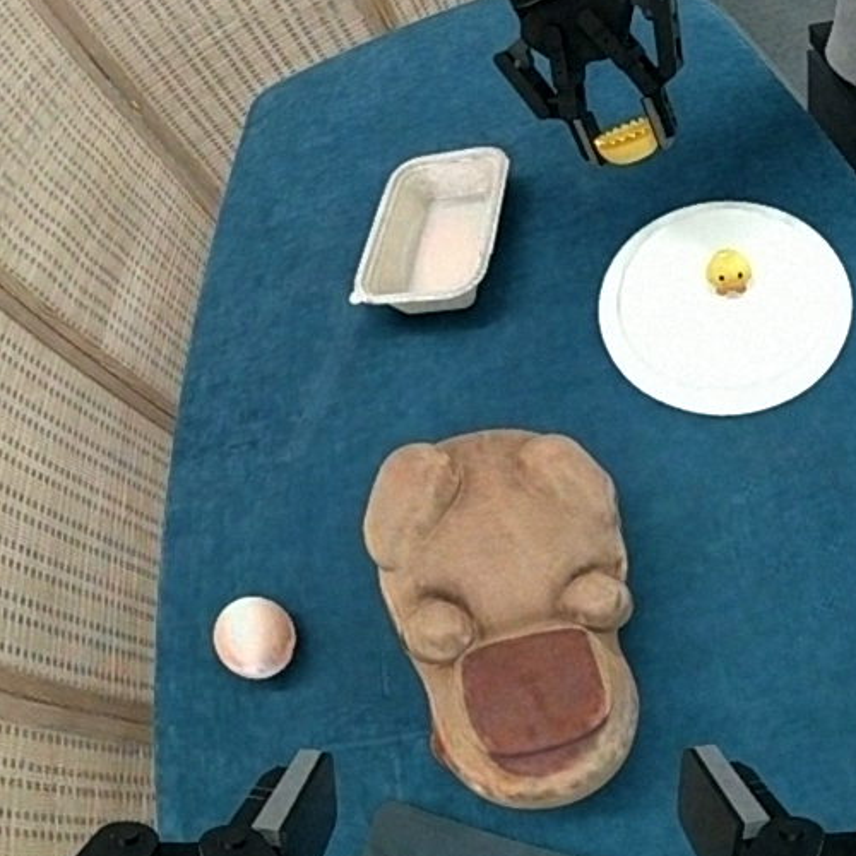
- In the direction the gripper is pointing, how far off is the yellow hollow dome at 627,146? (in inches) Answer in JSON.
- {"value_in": 9.6}
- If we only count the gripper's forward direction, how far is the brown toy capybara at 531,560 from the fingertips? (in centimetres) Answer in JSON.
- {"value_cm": 17.4}
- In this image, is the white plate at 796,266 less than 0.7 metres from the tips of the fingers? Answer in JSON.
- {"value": true}
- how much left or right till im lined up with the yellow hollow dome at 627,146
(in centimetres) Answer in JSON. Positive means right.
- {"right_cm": 8.6}
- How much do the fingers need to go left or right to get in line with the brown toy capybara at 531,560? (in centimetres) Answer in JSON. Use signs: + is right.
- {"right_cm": 1.6}
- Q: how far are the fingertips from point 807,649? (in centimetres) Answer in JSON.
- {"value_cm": 28.5}
